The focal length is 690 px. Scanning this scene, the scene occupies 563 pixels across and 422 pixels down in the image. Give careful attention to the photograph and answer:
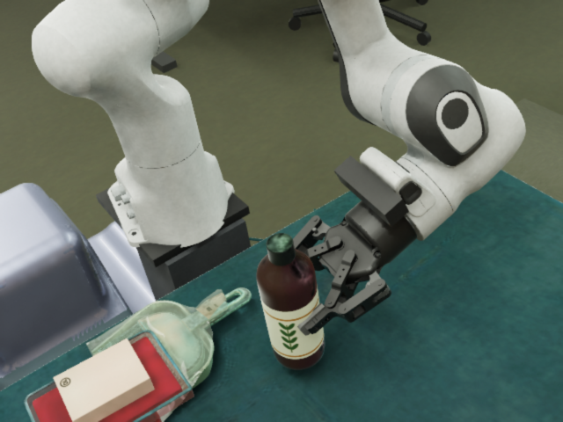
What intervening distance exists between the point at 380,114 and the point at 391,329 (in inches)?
11.30

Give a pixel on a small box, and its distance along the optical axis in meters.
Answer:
(86, 399), 0.586 meters

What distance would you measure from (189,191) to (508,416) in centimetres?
51.2

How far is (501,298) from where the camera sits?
0.896 m

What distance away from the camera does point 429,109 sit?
2.291ft

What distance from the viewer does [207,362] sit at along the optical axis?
0.841 meters

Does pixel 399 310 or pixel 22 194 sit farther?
pixel 22 194

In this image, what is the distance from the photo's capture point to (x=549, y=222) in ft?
3.236

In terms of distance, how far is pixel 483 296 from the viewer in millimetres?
902

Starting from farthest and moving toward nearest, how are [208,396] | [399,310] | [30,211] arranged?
1. [30,211]
2. [399,310]
3. [208,396]

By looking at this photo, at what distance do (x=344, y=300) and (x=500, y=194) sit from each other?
396 mm

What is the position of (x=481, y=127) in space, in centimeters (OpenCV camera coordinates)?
(21.1, -8.8, 72.6)

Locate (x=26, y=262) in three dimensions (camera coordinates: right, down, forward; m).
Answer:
(-0.378, 0.076, 1.024)

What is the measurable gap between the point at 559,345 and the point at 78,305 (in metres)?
0.721

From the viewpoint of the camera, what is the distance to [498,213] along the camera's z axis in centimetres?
101.3

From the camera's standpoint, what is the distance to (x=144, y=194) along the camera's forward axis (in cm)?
98.4

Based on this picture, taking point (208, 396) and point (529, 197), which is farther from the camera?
point (529, 197)

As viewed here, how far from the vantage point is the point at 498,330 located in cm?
86.0

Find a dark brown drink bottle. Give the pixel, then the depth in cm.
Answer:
(279, 292), 72.1 cm
